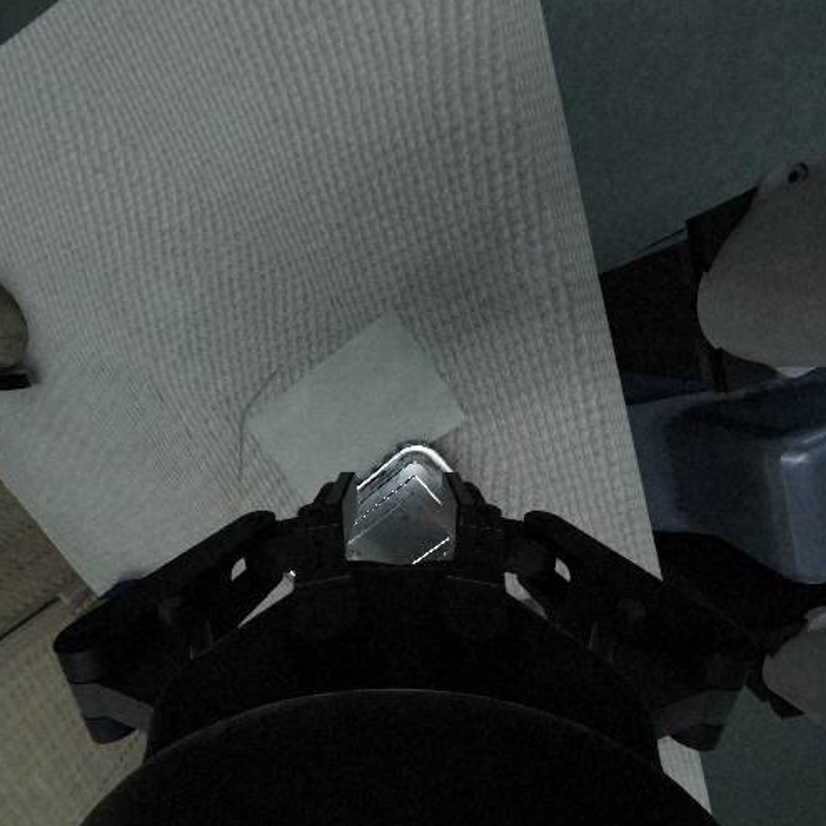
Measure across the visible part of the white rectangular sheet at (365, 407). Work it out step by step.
Actual size: about 21.5 cm
Endpoints: (280, 467), (430, 363)
Apparent size = sqrt((430 - 280)^2 + (467 - 363)^2) = 183 px
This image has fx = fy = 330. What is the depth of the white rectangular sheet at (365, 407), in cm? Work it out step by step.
Distance = focal length * actual size / apparent size = 330 * 21.5 / 183 = 38.8 cm
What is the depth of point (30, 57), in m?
0.293
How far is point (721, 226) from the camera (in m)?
0.292
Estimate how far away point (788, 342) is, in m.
0.277
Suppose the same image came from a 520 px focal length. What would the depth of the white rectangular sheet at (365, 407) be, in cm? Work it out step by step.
Distance = focal length * actual size / apparent size = 520 * 21.5 / 183 = 61.1 cm
